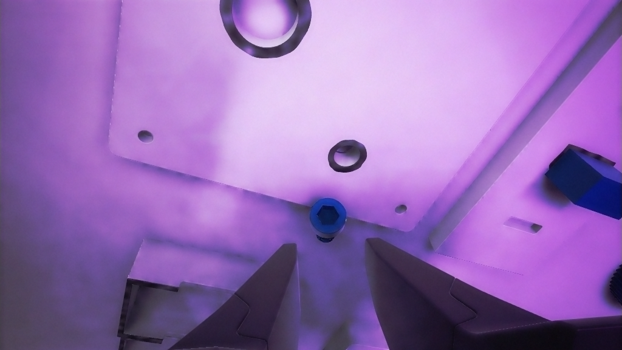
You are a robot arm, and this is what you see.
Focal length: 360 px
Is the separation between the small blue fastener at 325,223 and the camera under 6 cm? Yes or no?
No

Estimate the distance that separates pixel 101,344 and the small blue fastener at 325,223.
15.0 cm

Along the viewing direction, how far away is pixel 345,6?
9.1 cm

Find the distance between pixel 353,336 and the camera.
18.2 cm

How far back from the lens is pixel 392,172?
12.3 cm

